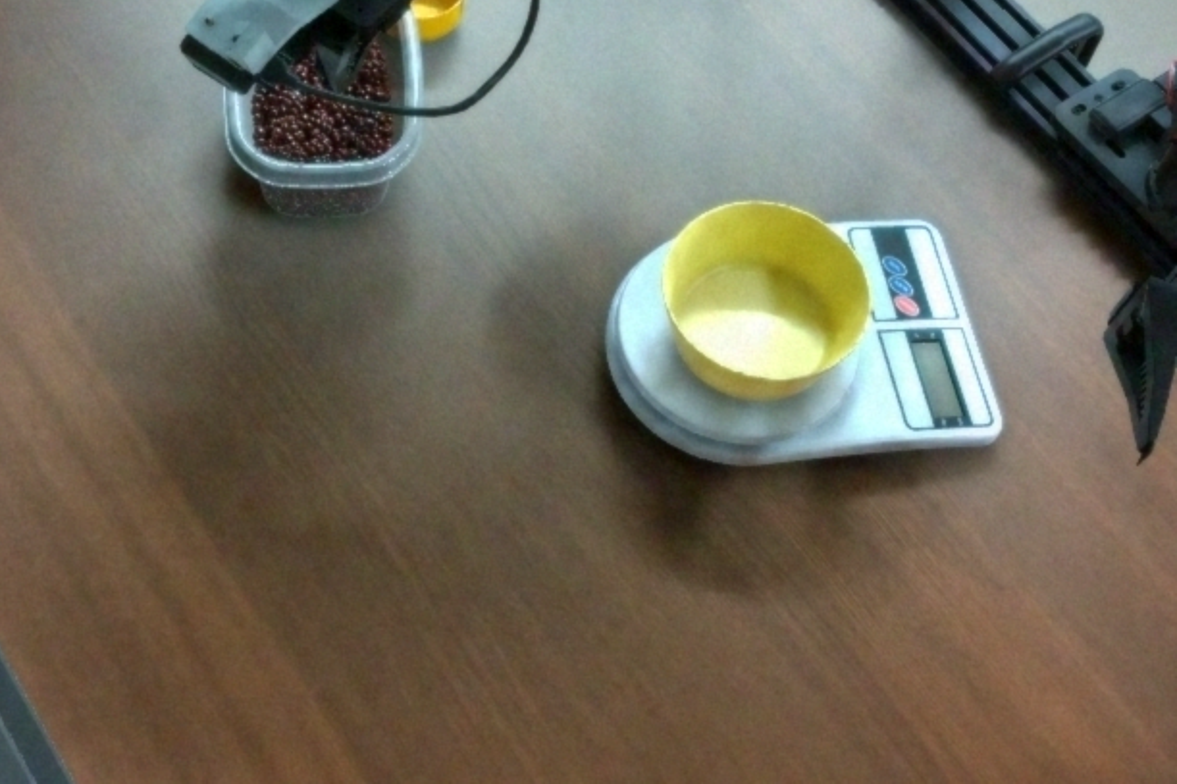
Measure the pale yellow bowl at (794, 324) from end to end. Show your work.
Physical size ≈ 11.8 cm
Endpoints: (680, 356), (841, 235)
Size in the image = √((841 - 680)² + (356 - 235)²) = 201 px
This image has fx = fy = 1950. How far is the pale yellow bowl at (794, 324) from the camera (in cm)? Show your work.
Depth = focal length × physical size / size in the image = 1950 × 11.8 / 201 = 114.5 cm
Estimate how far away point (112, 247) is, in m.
1.200
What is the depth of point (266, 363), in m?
1.160
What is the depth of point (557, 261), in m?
1.209
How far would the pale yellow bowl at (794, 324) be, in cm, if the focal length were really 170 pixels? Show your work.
Depth = focal length × physical size / size in the image = 170 × 11.8 / 201 = 10.0 cm
